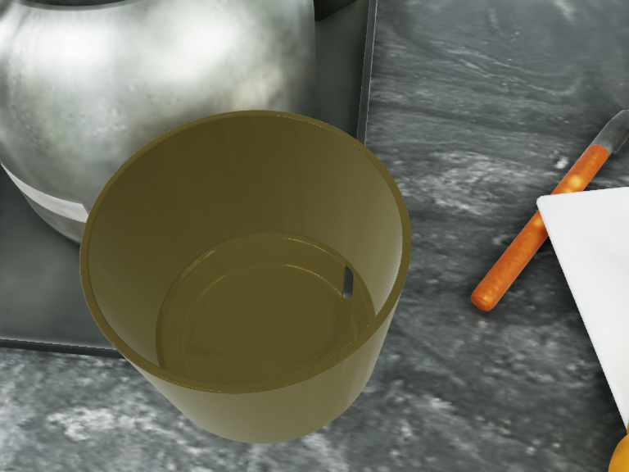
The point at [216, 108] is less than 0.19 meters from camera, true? No
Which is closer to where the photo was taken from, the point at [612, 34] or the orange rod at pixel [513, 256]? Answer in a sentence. Comparing the point at [612, 34] with the orange rod at pixel [513, 256], the nearer to the camera is the orange rod at pixel [513, 256].
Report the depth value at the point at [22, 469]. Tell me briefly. The depth of the point at [22, 469] is 0.260 meters.
